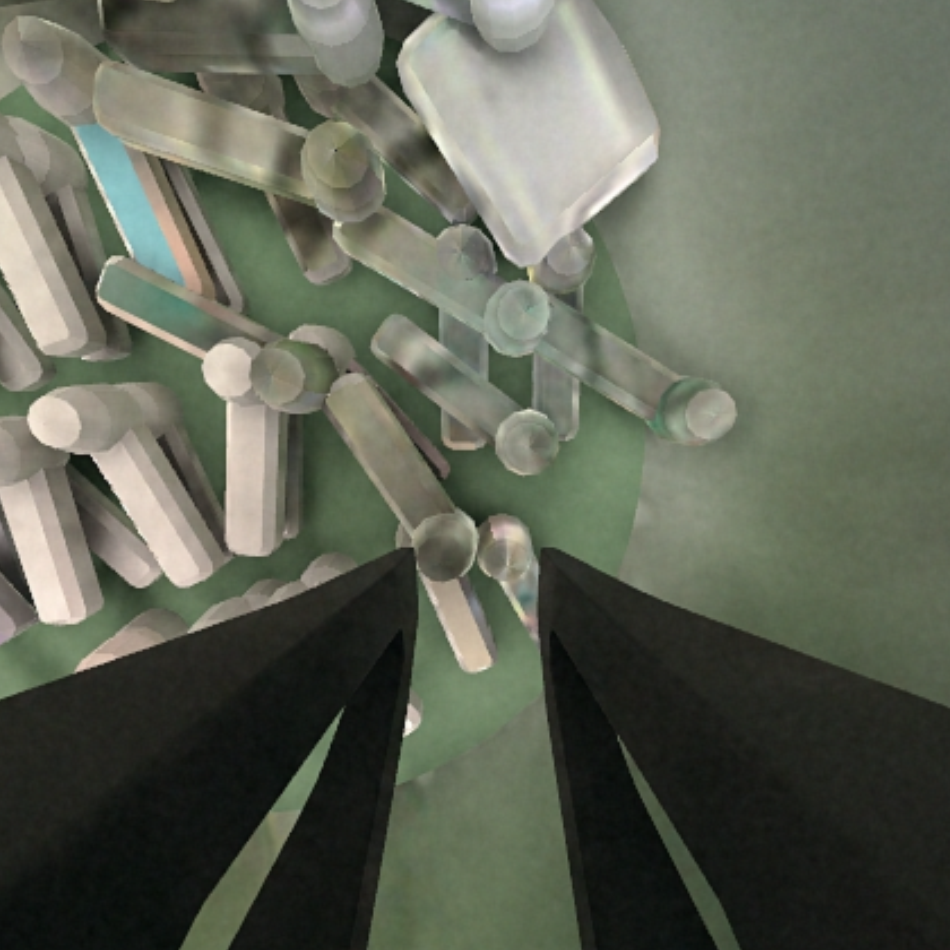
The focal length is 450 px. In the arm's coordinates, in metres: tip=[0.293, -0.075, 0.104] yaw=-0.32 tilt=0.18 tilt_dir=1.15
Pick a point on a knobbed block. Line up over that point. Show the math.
Knobbed block: pixel (347, 403)
Spot straight below the gripper: (477, 542)
Offset right in the image ≈ -0.026 m
Offset up in the image ≈ 0.030 m
Image right, in the arm's axes = (cos(yaw), sin(yaw)) = (cos(-0.32), sin(-0.32)) = (0.949, -0.315)
Image up, in the arm's axes = (-sin(yaw), cos(yaw)) = (0.315, 0.949)
Move = offset right · image right + offset up · image up = -0.026 · (0.949, -0.315) + 0.030 · (0.315, 0.949) = (-0.015, 0.037) m
Goal = tip + move = (0.293, -0.075) + (-0.015, 0.037) = (0.278, -0.038) m
Distance to move = √((-0.015)² + 0.037²) = 0.040 m
Lined up to begin with (within 0.02 m)? 0.040 ≥ 0.02, so no
